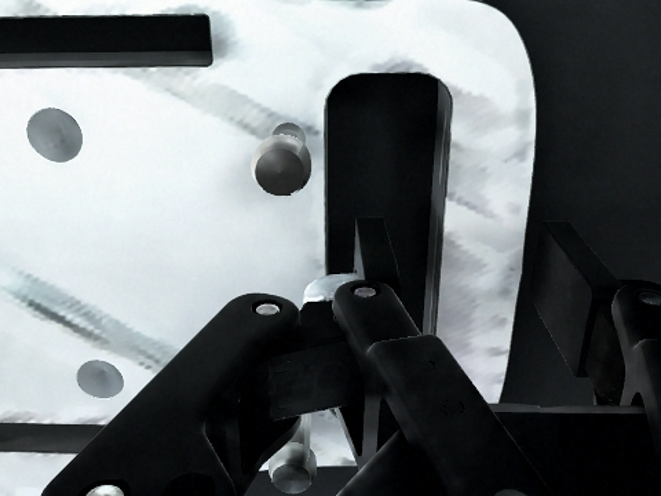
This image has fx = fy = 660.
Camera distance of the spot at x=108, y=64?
14.8 centimeters
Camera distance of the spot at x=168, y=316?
17.3 centimeters
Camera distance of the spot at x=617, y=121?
17.1 centimeters
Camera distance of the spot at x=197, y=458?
8.4 centimeters
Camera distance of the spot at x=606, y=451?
9.1 centimeters
